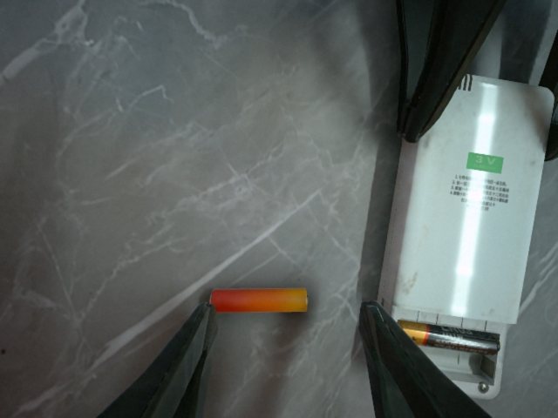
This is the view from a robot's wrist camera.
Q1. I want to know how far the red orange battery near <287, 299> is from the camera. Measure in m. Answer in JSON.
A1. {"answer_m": 0.112}

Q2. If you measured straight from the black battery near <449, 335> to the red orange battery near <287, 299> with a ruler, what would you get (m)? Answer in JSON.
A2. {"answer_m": 0.070}

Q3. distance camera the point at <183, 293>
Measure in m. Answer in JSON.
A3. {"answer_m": 0.119}

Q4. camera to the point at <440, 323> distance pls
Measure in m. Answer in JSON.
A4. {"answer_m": 0.111}

